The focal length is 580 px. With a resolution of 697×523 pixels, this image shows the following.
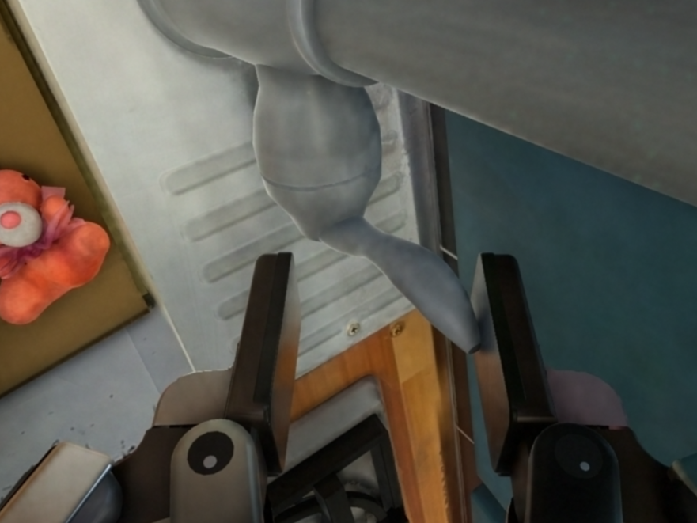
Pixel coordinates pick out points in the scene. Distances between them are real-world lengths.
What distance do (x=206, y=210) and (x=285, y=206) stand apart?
5.6 cm

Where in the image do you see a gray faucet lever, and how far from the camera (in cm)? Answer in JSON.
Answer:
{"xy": [304, 132], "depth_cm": 13.3}

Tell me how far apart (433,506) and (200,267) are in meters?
0.26

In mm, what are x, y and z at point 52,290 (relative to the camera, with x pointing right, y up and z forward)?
(-121, -12, 245)

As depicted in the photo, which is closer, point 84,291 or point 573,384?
point 573,384

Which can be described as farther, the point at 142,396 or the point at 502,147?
the point at 142,396

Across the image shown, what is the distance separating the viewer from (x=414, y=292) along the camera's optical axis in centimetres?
11.8

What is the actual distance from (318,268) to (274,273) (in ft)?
0.40

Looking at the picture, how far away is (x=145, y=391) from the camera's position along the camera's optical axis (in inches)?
10.43

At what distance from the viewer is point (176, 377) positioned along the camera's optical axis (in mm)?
269

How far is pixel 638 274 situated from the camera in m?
0.12

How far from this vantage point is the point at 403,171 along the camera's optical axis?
0.766 ft

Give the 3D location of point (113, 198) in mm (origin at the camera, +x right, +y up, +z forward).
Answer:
(-70, 19, 176)

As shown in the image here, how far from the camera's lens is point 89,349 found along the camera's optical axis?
29.4 cm

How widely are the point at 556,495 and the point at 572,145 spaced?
0.05 metres

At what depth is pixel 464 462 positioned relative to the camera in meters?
0.36

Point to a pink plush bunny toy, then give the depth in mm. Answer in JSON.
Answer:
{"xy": [42, 229], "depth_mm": 235}

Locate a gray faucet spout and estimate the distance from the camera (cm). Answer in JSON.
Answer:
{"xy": [657, 117], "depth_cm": 5.4}

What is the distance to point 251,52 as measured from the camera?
125 millimetres

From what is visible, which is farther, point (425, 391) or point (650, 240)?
point (425, 391)
